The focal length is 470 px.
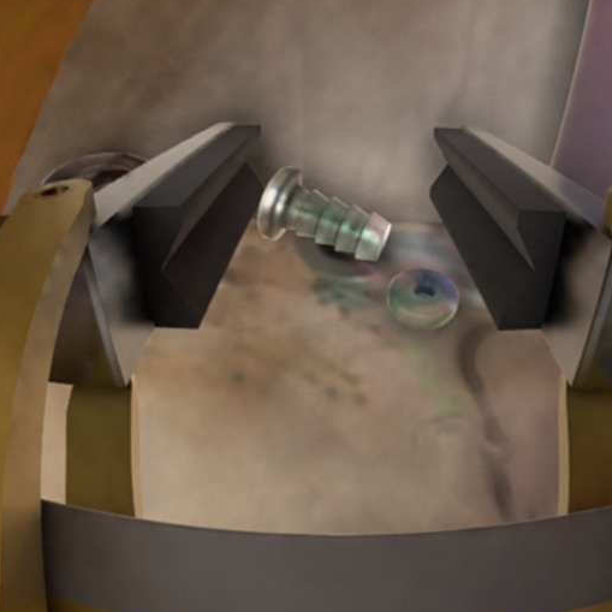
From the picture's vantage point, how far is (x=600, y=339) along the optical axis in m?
0.053

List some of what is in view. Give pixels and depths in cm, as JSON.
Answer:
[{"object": "small metal hose fitting", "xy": [275, 218], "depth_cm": 12.9}, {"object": "small disc", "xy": [432, 292], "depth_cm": 11.7}]

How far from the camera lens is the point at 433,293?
117 mm

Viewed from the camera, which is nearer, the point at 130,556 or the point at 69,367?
the point at 130,556

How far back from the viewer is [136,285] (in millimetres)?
66

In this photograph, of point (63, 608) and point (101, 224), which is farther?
point (101, 224)

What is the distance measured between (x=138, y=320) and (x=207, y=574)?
54 mm

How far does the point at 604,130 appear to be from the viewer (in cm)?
8.7

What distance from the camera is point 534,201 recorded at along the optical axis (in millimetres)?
62

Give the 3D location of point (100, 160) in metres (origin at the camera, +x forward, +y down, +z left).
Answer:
(0.128, -0.042, 0.062)

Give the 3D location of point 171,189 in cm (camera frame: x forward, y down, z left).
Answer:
(7.0, -1.8, 2.1)

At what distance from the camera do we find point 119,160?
5.08 inches

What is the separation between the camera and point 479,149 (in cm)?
9.2

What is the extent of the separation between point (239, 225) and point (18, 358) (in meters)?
0.081

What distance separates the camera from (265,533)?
20 mm

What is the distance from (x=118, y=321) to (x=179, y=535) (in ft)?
0.150

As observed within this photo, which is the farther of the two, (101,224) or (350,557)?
(101,224)

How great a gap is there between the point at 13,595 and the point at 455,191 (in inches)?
4.40
